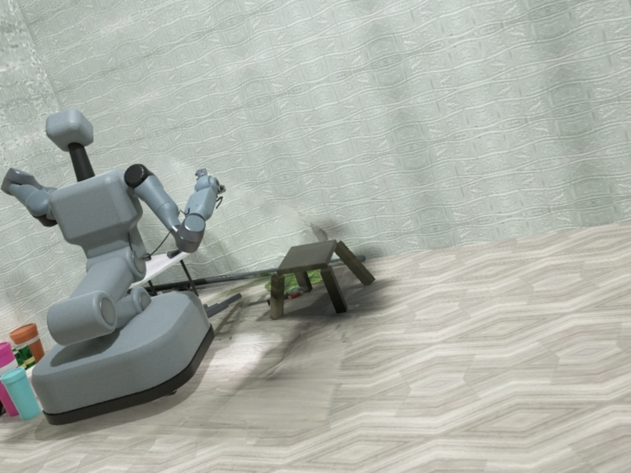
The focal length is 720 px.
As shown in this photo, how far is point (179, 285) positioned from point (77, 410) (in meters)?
1.520

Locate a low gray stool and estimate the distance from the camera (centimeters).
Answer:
(303,263), 286.8 centimeters

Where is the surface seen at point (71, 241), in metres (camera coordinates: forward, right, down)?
(2.820, -0.961, 0.021)

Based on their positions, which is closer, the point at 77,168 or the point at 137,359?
the point at 137,359

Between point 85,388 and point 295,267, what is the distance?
2.960ft

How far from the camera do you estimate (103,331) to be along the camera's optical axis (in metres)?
2.452

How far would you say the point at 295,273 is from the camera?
10.553 ft

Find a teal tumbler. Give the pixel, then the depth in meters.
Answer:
(27, 410), 2.834 meters

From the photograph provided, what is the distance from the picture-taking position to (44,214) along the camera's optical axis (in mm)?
2848

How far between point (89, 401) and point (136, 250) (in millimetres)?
641

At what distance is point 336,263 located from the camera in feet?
11.349

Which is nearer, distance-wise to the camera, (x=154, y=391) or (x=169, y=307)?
(x=154, y=391)

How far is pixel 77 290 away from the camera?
2.602 meters

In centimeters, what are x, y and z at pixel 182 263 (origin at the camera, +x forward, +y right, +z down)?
(365.2, -67.6, 14.0)

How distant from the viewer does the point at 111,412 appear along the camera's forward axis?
2489mm

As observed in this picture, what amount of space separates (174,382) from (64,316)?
0.436 meters

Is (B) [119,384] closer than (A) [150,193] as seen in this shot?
Yes

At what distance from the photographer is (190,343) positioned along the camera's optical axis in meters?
2.622

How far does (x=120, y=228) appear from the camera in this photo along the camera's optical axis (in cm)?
279.6
